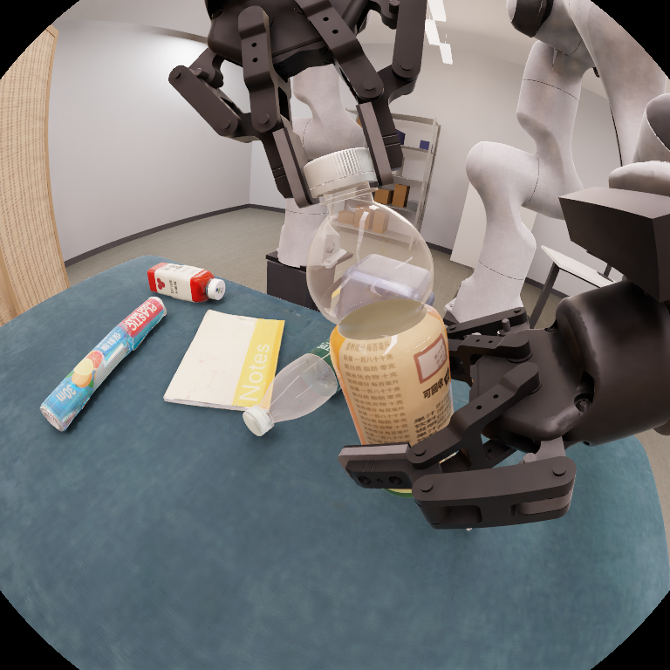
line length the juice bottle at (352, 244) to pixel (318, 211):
0.632 metres
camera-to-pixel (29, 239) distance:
0.550 metres
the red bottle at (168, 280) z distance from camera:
0.525 metres
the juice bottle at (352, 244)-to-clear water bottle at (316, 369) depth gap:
0.232 metres
